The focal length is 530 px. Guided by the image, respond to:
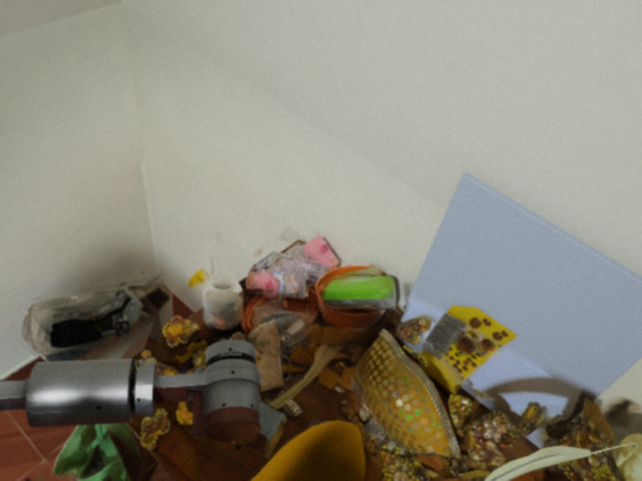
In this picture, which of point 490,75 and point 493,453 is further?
point 493,453

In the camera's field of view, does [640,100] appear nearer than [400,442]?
Yes

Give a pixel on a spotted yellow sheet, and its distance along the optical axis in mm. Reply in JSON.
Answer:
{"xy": [465, 340], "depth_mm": 954}

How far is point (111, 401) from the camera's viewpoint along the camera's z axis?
0.588m

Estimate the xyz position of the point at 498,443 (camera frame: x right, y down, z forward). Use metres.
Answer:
(0.287, 0.329, 0.863)

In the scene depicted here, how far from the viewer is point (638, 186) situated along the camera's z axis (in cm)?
69.2

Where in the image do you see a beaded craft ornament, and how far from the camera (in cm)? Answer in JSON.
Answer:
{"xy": [571, 448], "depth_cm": 62.4}

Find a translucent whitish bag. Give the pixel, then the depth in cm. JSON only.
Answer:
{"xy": [95, 308], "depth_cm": 162.6}

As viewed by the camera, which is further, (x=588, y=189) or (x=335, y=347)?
(x=335, y=347)

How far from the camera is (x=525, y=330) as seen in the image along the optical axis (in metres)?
0.861

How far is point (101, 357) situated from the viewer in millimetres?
1578

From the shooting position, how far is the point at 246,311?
1.086 m

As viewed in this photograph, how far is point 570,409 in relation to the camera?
0.880 meters

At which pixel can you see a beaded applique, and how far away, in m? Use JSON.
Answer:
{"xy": [494, 451], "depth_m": 0.862}

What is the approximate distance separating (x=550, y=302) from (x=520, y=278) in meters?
0.055

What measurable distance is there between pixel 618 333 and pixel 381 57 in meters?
0.544

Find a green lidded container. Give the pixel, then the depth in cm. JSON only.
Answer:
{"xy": [354, 290], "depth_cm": 103.1}

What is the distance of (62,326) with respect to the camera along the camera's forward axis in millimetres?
1563

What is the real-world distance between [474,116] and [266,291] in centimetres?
55.1

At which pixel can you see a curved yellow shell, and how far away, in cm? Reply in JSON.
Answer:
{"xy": [383, 366], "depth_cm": 91.6}

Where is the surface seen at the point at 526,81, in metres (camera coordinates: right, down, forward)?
(0.277, -0.215, 0.720)

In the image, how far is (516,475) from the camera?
24.35 inches

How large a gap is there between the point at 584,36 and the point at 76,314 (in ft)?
4.927
